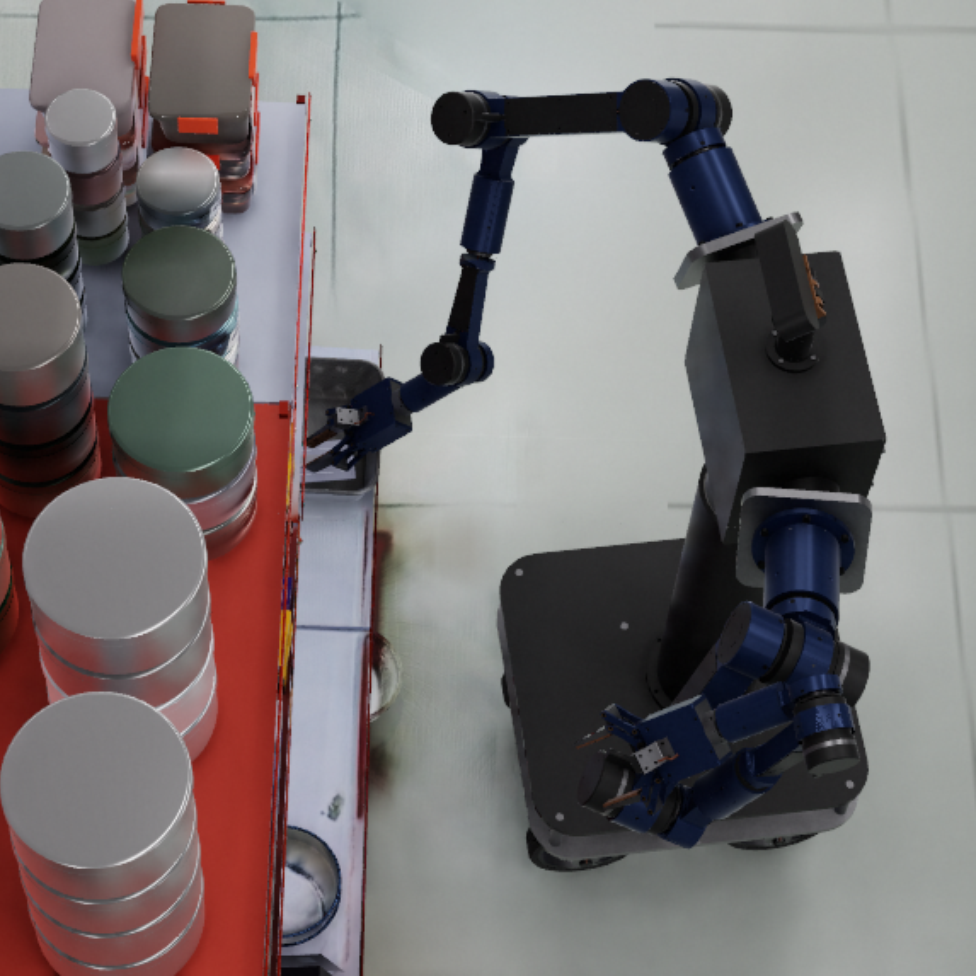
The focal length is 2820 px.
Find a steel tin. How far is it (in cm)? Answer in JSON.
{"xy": [123, 809], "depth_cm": 289.5}
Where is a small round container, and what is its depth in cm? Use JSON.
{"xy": [174, 174], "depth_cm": 355.9}
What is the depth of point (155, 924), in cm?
304.8
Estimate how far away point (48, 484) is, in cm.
344.5
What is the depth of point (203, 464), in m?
3.288
